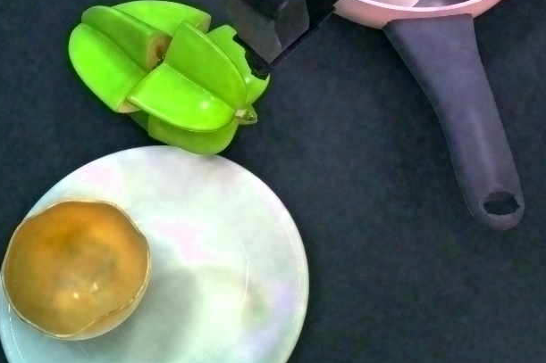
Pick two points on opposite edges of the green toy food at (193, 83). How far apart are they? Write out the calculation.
Actual span ≈ 3.7 cm
Edge pixels: (163, 61), (248, 123)
Span in pixels = √((248 - 163)² + (123 - 61)²) = 105 px
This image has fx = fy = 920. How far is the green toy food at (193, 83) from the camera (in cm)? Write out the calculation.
Distance from the camera = focal length · actual span / span in pixels = 920 · 3.7 / 105 = 32.4 cm
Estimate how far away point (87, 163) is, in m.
0.332
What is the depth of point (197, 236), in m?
0.321
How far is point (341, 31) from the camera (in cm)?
37.9
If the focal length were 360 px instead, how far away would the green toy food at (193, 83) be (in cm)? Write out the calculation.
Distance from the camera = focal length · actual span / span in pixels = 360 · 3.7 / 105 = 12.7 cm
